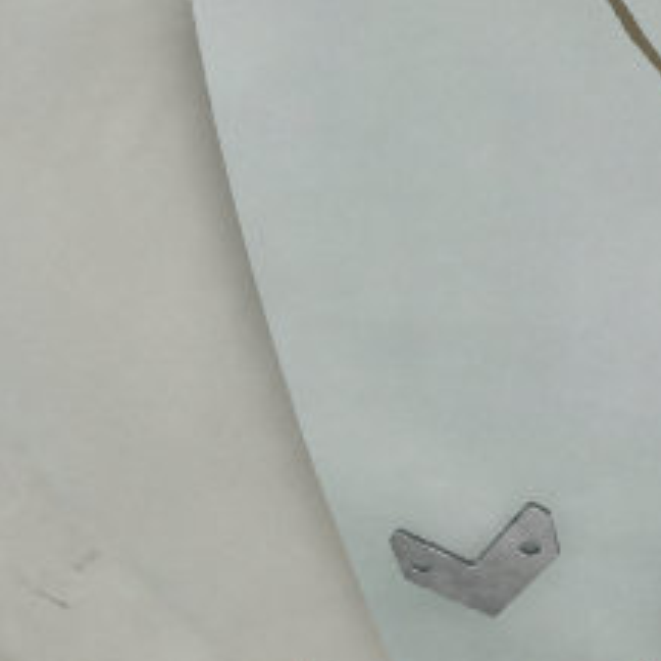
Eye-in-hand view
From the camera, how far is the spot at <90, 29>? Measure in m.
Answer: 0.116 meters
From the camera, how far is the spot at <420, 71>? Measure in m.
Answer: 0.090 meters
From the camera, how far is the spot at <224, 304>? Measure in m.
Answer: 0.135 meters
